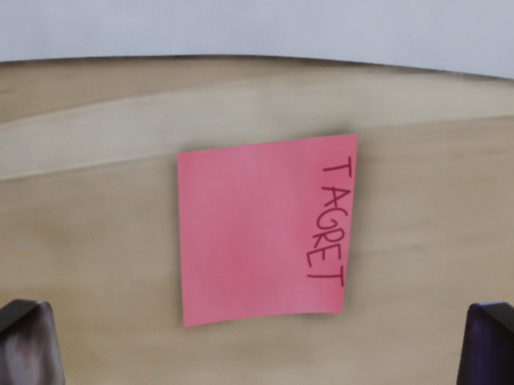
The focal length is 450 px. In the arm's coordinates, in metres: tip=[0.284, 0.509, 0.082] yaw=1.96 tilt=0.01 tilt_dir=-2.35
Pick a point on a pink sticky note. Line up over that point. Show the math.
Pink sticky note: pixel (293, 235)
Spot straight below the gripper: (264, 229)
Gap right in the image ≈ 0.012 m
Gap up in the image ≈ -0.003 m
Image right, in the arm's axes = (cos(yaw), sin(yaw)) = (cos(1.96), sin(1.96)) = (-0.379, 0.925)
Image up, in the arm's axes = (-sin(yaw), cos(yaw)) = (-0.925, -0.379)
Move = gap right · image right + gap up · image up = 0.012 · (-0.379, 0.925) + (-0.003) · (-0.925, -0.379) = (-0.002, 0.012) m
Target = tip + move = (0.284, 0.509) + (-0.002, 0.012) = (0.282, 0.521) m
Length of the move = √((-0.002)² + 0.012²) = 0.012 m
Lined up to begin with (within 0.02 m)? 0.012 < 0.02, so yes
